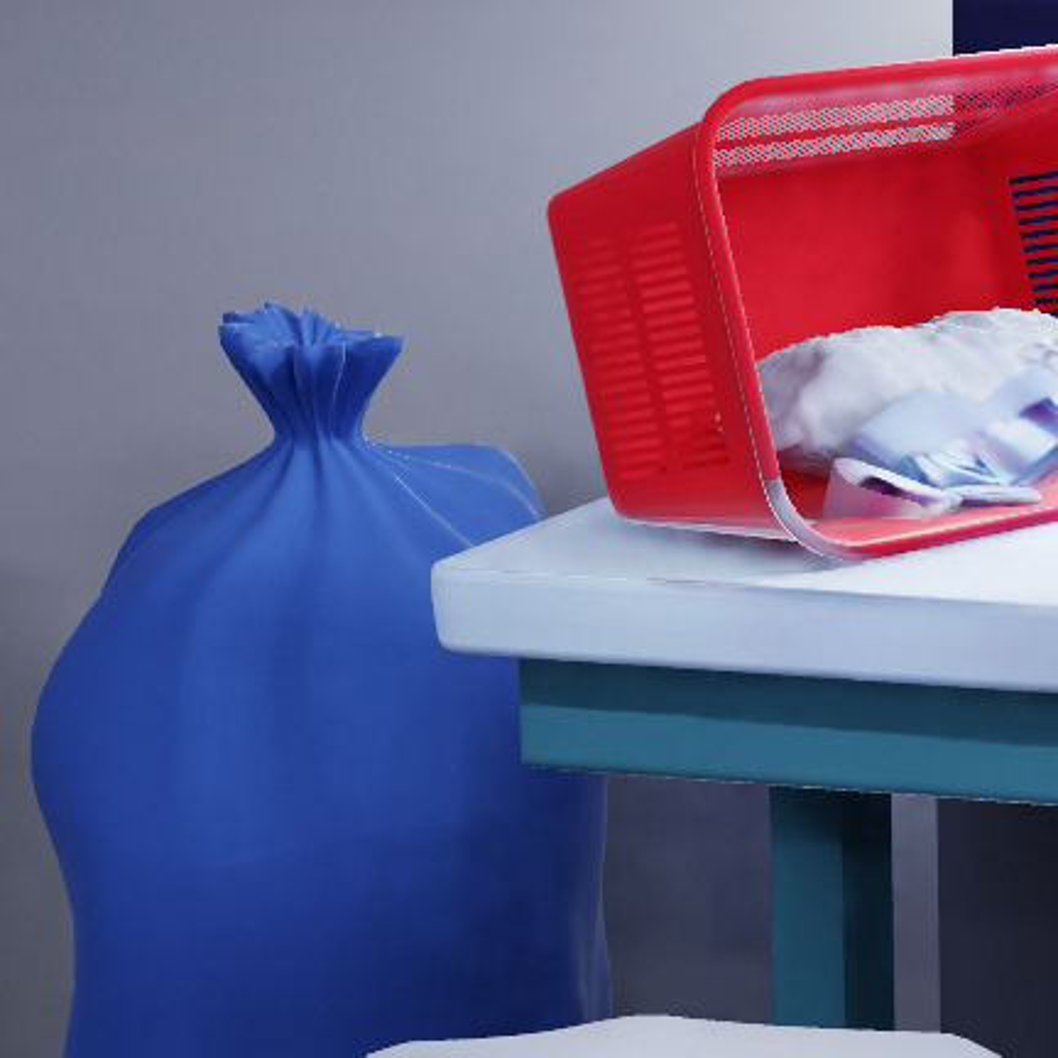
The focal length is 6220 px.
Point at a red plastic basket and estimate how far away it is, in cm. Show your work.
Position in the image: (686, 331)
Edge pixels: (877, 63), (976, 538)
Span in the image = sqrt((976 - 877)^2 + (538 - 63)^2) = 485 px
Actual span: about 34.4 cm
Depth = focal length * actual span / span in the image = 6220 * 34.4 / 485 = 441.2 cm
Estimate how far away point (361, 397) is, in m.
5.204
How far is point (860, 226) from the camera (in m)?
4.699
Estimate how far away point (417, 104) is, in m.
5.528
